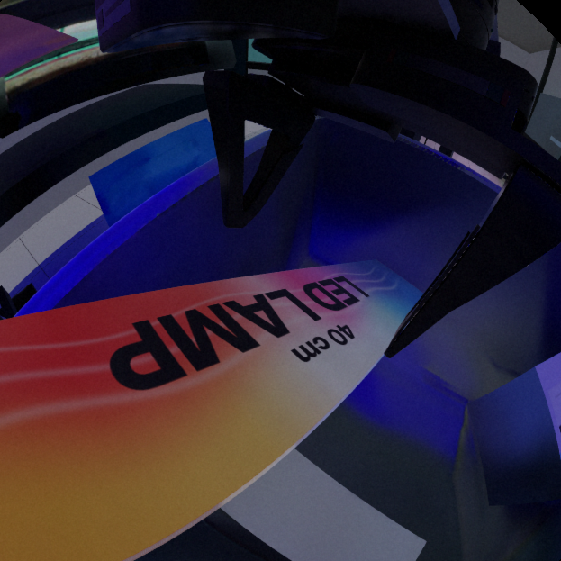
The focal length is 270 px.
Q1. The small white box located at [367, 544] is how far from point [372, 345]?
A. 0.14 metres
B. 0.27 metres
C. 0.07 metres
D. 0.04 metres
A1. A. 0.14 metres

Q2. Checking: how far is point [380, 167] from point [331, 416]?
A. 0.25 metres
B. 0.53 metres
A2. A. 0.25 metres

Q3. What depth would a depth sensor at the camera report for the small white box located at [367, 544]?
A. 0.39 metres
B. 0.74 metres
C. 0.11 metres
D. 0.21 metres
A3. C. 0.11 metres

Q4. What depth would a depth sensor at the camera report for point [398, 413]?
A. 0.23 metres
B. 0.13 metres
A4. A. 0.23 metres

Q5. Camera-to-point [372, 345] range?
A. 0.13 metres
B. 0.26 metres
A5. A. 0.13 metres

